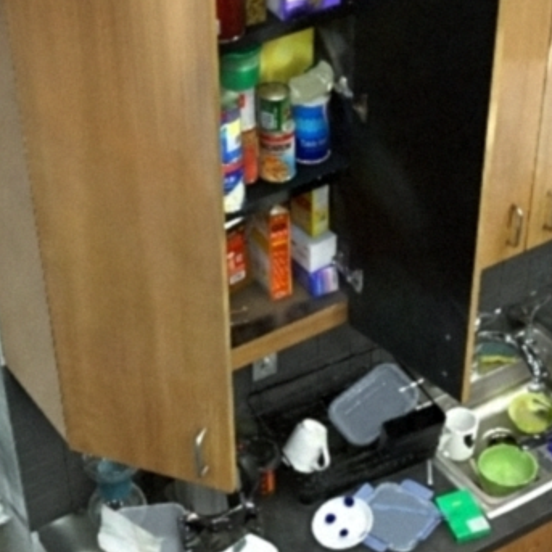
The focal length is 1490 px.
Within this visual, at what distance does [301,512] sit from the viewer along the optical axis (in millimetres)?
3444

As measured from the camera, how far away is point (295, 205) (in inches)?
122.34

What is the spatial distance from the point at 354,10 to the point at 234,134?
31.3 centimetres

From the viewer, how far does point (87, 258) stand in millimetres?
2576

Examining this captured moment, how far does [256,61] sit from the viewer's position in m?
2.740

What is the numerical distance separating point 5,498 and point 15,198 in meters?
1.086

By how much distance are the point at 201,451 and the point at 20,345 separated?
1.479 feet

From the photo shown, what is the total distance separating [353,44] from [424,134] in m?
0.227

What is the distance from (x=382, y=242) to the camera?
9.722ft

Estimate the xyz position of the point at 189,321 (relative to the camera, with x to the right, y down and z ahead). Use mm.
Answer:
(-149, 78, 2576)

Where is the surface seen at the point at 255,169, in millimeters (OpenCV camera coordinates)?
(-40, -204, 2901)

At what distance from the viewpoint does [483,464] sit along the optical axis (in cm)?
366.6

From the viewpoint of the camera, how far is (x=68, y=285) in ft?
8.641

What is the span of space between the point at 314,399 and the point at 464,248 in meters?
1.007

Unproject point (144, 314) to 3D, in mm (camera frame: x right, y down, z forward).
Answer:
(-228, 67, 2607)

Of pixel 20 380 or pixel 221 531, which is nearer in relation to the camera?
pixel 221 531

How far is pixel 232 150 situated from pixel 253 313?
1.590 feet

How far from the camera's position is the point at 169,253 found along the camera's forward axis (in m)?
2.498

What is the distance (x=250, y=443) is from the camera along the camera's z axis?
11.258ft
